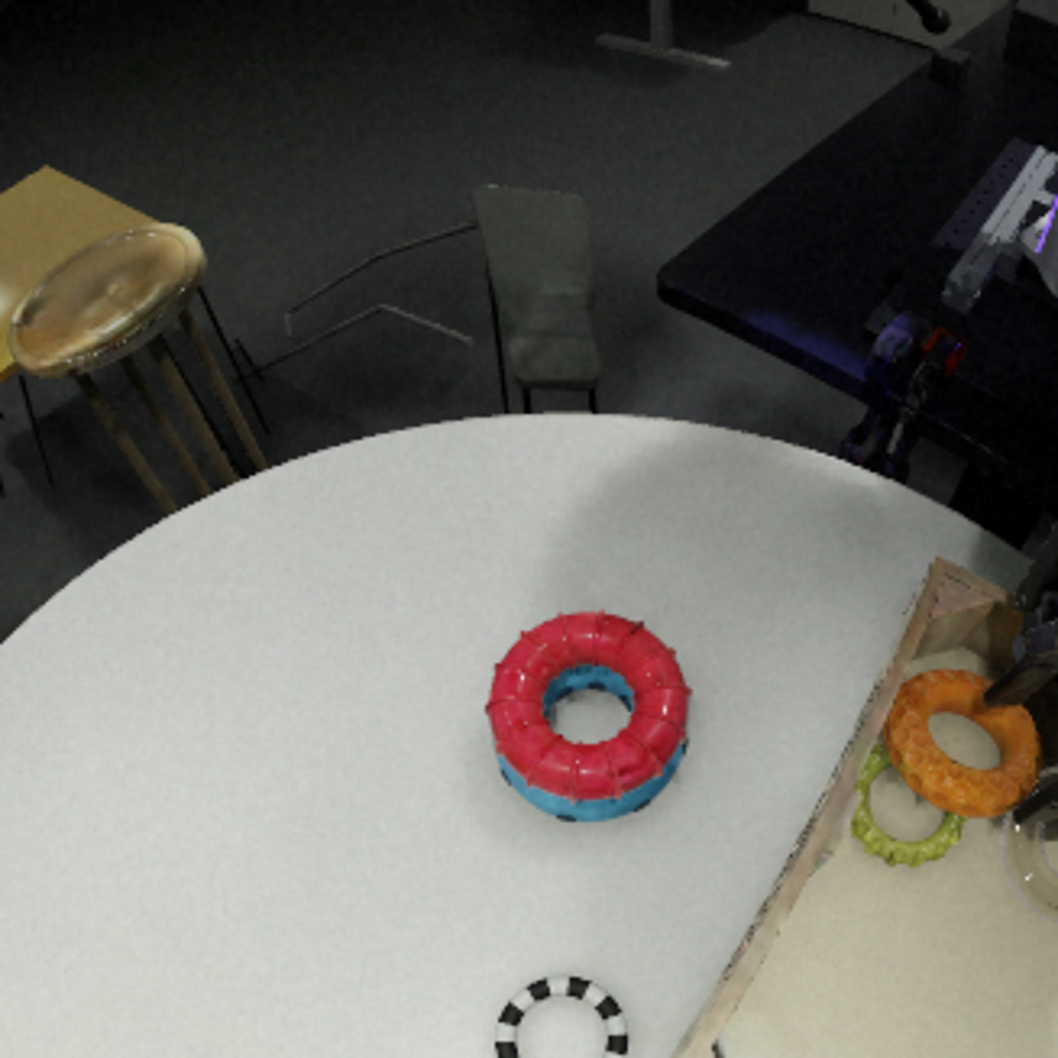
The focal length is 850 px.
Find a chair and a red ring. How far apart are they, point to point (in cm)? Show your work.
Chair: pixel (561, 354), depth ~ 114.4 cm
Red ring: pixel (516, 723), depth ~ 38.2 cm
Offset across the image ~ 39.4 cm
Depth offset = 114.4 - 38.2 = 76.2 cm
Straight-line distance = sqrt(offset across the image**2 + depth offset**2) = sqrt(39.4**2 + 76.2**2) = 85.8 cm
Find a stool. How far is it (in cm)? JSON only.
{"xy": [124, 305], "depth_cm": 125.4}
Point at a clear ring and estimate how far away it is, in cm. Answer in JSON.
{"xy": [1017, 852], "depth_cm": 34.6}
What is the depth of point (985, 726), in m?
0.389
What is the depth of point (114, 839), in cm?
43.1
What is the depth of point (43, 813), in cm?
44.3
